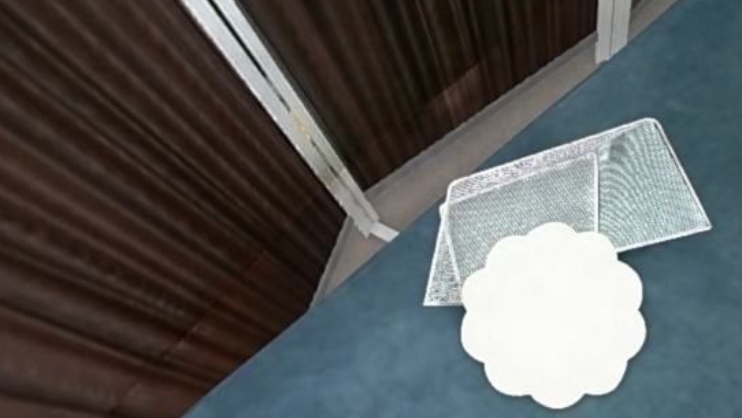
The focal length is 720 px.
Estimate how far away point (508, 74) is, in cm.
141.0
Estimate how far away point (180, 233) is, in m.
0.94
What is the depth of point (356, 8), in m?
1.02
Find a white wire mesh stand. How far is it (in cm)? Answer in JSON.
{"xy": [535, 171], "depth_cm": 72.1}
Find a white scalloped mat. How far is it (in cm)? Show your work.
Pixel: (575, 292)
Endpoints: (464, 346), (641, 285)
Size in pixels = sqrt((641 - 464)**2 + (346 - 285)**2) = 187 px
Physical size ~ 17.4 cm
Distance from the camera = focal length * physical size / size in pixels = 720 * 17.4 / 187 = 67.0 cm
